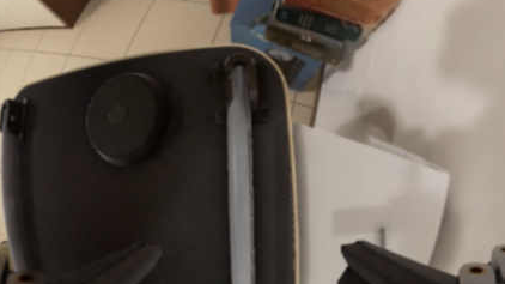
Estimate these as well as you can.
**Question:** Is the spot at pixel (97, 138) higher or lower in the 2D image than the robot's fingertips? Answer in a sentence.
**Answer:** In the 2D image, the spot at pixel (97, 138) appears higher than the robot's fingertips.

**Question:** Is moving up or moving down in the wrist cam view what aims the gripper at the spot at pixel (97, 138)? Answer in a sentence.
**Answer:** In the camera picture, the jaws need to travel toward the spot at pixel (97, 138) by going up.

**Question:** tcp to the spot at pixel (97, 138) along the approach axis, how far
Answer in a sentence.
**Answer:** The fingertips would draw even with the spot at pixel (97, 138) after a forward move of 4.9 cm.

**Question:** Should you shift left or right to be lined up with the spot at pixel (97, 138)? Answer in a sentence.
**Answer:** To bring the tool in line with the spot at pixel (97, 138), nudge it left.

